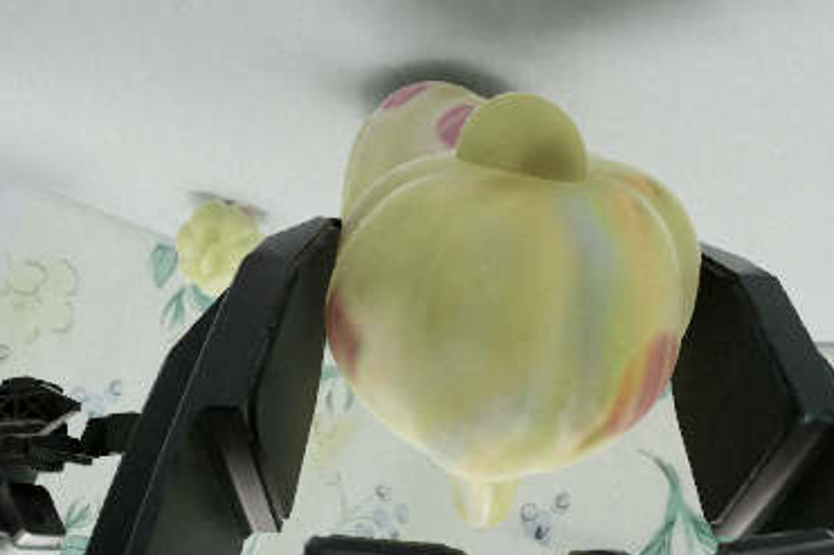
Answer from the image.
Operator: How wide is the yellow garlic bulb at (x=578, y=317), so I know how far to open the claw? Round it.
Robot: 5 cm
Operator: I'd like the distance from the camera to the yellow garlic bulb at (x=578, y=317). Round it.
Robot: 7 cm
